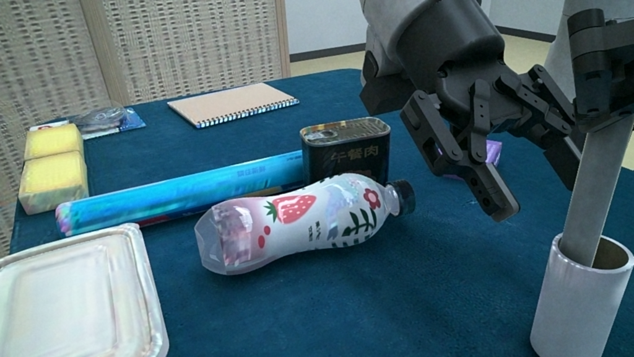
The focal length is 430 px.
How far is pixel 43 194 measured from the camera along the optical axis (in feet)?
1.678

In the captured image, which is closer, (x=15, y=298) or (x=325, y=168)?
(x=15, y=298)

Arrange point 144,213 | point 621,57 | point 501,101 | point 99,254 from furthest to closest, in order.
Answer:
1. point 144,213
2. point 99,254
3. point 501,101
4. point 621,57

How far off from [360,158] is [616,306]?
26.6cm

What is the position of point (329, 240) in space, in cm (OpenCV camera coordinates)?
(1.1, 5.8, 40.5)

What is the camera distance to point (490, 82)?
0.337m

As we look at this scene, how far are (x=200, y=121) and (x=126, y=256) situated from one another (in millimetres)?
412

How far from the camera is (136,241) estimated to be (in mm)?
387

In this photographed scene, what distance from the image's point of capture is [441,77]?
32.7 centimetres

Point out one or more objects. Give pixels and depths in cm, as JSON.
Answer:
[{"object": "brown spiral notebook", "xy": [225, 101], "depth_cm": 84.0}, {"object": "yellow sponge", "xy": [37, 175], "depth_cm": 54.8}, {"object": "strawberry drink bottle", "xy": [339, 207], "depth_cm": 39.9}]

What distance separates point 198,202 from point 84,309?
182 millimetres

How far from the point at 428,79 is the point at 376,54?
73mm

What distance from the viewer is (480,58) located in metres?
0.337

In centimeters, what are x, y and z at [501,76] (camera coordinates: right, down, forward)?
(14.1, -7.7, 33.0)

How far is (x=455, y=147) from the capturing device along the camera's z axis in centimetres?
29.5

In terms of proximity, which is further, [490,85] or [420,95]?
[490,85]

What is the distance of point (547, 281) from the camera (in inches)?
11.63

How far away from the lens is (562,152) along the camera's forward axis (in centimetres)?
33.1
